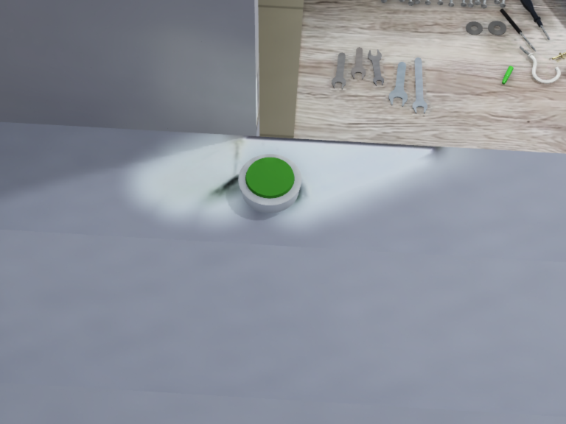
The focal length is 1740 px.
Input: i need the depth for the flat wrench at (400, 83)
Roughly is fine.
Output: 2.2 meters
Input: Does the white screw hook at (537, 79) fall at a range of less than 1 meter from the camera? (Y/N)
Output: N
Input: How far does the green-topped cylinder at (281, 176) lie from the point of view of this shot? Roughly is fine.
Output: 2.0 meters
Input: If I'm looking through this camera, how far away is the surface at (287, 205)? Roughly is fine.
Output: 2.0 meters
Input: What's the distance from my viewpoint to the surface at (424, 107)? Roughly is fine.
Output: 2.2 meters
Input: How far are the surface at (265, 212) and the white screw hook at (537, 79) from each other? Roughly is fine.
Output: 0.4 meters
Input: What distance separates the surface at (421, 65) from the camera? Roughly is fine.
Output: 2.2 meters
